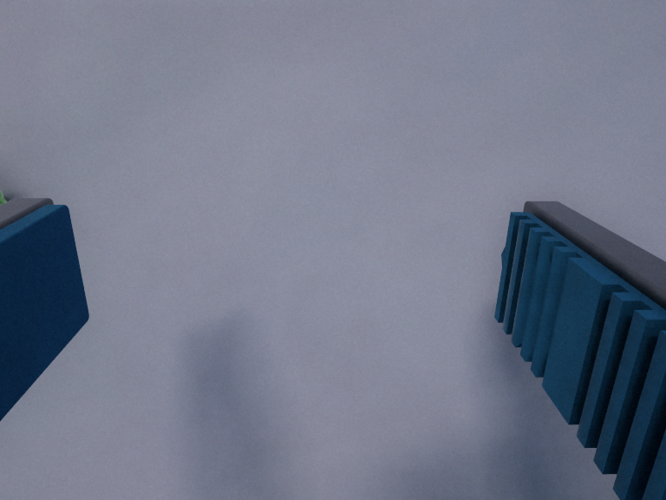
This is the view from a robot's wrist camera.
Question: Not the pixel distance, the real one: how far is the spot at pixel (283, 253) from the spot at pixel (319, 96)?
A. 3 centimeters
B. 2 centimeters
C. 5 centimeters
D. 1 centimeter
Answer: C.

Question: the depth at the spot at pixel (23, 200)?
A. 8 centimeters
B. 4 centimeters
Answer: A.

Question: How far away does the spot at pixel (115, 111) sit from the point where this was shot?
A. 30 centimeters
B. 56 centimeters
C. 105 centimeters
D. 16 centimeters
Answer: D.

